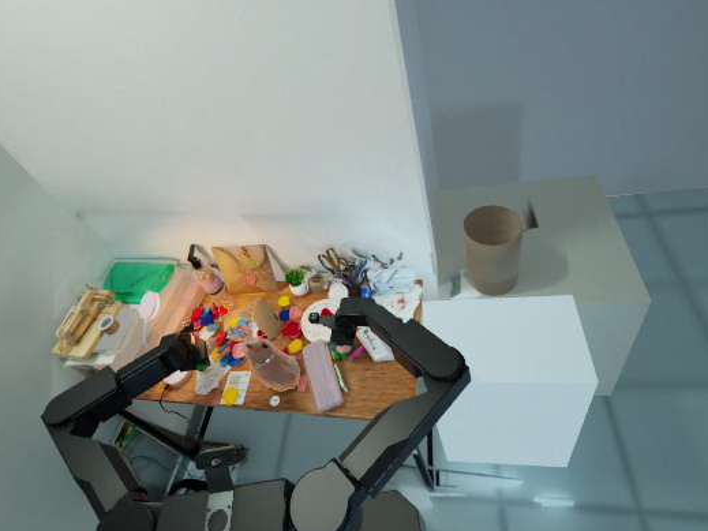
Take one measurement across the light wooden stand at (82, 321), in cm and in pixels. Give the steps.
Actual size: about 12.8 cm
Edges: (68, 313), (103, 335)
Size in pixels = sqrt((103 - 68)^2 + (335 - 313)^2) = 41 px
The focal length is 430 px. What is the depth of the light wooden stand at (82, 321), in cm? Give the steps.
Depth = focal length * actual size / size in pixels = 430 * 12.8 / 41 = 134.2 cm
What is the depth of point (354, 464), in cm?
84.2
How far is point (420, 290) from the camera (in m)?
1.39
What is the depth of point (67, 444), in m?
0.99
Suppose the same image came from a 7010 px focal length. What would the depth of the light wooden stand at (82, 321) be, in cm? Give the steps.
Depth = focal length * actual size / size in pixels = 7010 * 12.8 / 41 = 2188.5 cm
